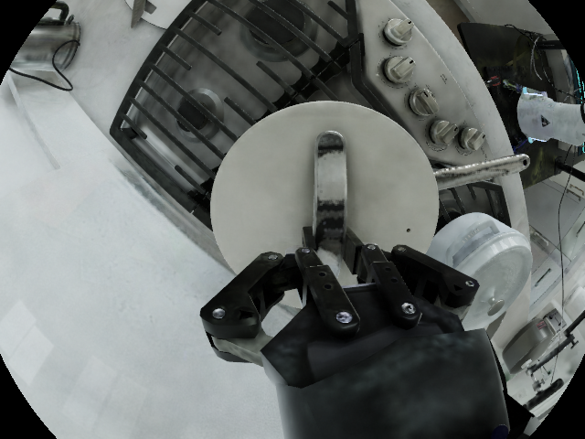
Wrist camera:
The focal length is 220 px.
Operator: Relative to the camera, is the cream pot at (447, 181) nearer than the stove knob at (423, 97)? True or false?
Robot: True.
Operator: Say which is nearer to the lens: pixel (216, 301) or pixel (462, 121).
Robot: Pixel (216, 301).
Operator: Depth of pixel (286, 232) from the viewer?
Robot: 18.3cm.
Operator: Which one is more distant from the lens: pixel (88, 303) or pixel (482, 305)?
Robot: Pixel (482, 305).
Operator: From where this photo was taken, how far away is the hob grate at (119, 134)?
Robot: 30.0cm.
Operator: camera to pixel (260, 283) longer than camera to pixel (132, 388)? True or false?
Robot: False.
